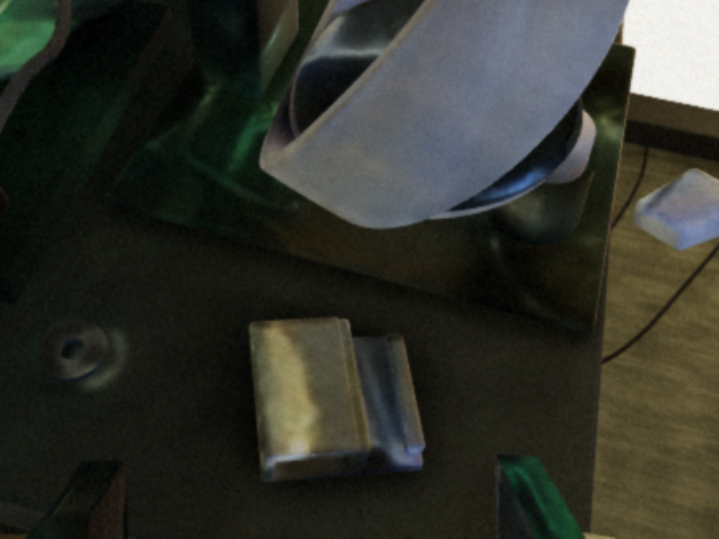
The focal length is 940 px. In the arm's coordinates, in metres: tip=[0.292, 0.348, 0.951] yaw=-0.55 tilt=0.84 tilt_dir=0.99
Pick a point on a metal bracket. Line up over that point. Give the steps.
Metal bracket: pixel (329, 389)
Where the gripper would land: below the picture
Offset right in the picture ≈ 0.004 m
Offset up in the picture ≈ 0.055 m
Picture right, in the arm's axes = (cos(yaw), sin(yaw)) = (cos(-0.55), sin(-0.55)) = (0.853, -0.523)
Picture up, in the arm's axes = (-sin(yaw), cos(yaw)) = (0.523, 0.853)
Move = offset right × picture right + offset up × picture up = 0.004 × (0.853, -0.523) + 0.055 × (0.523, 0.853) = (0.032, 0.045) m
New position = tip + move = (0.292, 0.348) + (0.032, 0.045) = (0.324, 0.393) m
Length of the move = √(0.032² + 0.045²) = 0.055 m
Already lined up (within 0.02 m)? 0.055 ≥ 0.02, so no
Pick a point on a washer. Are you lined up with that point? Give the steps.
Washer: pixel (68, 371)
Where the gripper would land: below the picture
Offset right in the picture ≈ -0.069 m
Offset up in the picture ≈ 0.066 m
Picture right, in the arm's axes = (cos(yaw), sin(yaw)) = (cos(-0.55), sin(-0.55)) = (0.853, -0.523)
Picture up, in the arm's axes = (-sin(yaw), cos(yaw)) = (0.523, 0.853)
Move = offset right × picture right + offset up × picture up = -0.069 × (0.853, -0.523) + 0.066 × (0.523, 0.853) = (-0.024, 0.092) m
New position = tip + move = (0.292, 0.348) + (-0.024, 0.092) = (0.268, 0.440) m
Length of the move = √((-0.024)² + 0.092²) = 0.095 m
Lined up (within 0.02 m)? 0.095 ≥ 0.02, so no
